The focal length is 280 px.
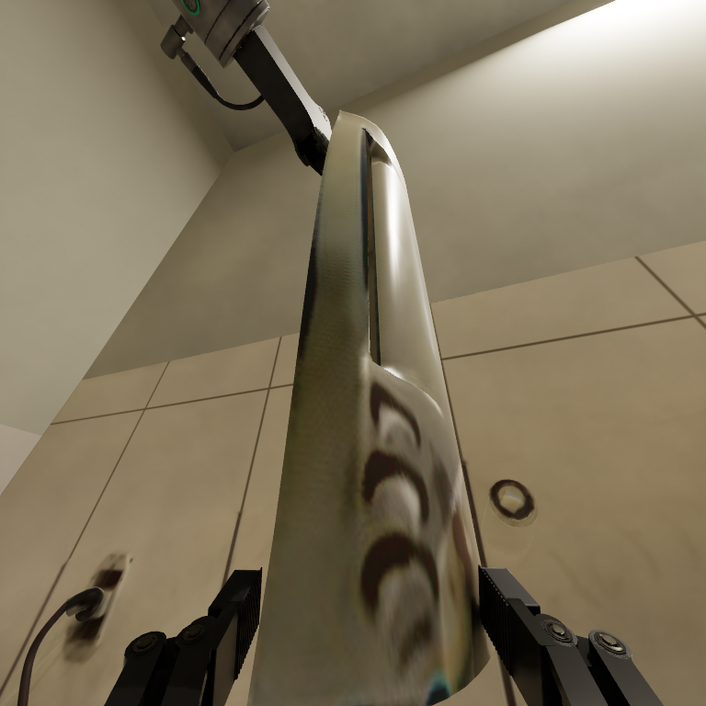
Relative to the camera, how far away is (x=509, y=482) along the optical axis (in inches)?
12.69

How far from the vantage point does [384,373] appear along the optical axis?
10.1cm

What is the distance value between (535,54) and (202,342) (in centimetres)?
154.5

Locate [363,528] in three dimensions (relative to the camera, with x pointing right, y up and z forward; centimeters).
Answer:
(0.3, -4.6, 7.3)

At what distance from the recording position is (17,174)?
727mm

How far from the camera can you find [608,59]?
0.827 metres

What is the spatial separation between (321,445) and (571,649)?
0.073m

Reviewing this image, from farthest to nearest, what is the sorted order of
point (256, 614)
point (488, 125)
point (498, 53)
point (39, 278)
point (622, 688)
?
point (498, 53) → point (488, 125) → point (39, 278) → point (256, 614) → point (622, 688)

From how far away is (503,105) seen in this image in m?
0.890

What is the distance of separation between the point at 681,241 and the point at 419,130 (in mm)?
886

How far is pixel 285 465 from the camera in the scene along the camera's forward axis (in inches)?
2.97

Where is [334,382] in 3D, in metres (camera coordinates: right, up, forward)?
(-0.006, -0.010, 0.089)

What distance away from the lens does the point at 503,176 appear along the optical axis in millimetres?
675

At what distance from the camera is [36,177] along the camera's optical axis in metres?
0.765

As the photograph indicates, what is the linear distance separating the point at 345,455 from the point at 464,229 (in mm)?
662

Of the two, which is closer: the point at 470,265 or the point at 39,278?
the point at 470,265

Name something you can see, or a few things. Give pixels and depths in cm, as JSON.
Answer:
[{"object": "beige cover", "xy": [388, 597], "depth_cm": 6.7}, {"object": "dark cord", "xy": [87, 597], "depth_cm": 37.3}]

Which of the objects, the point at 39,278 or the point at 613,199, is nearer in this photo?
the point at 613,199
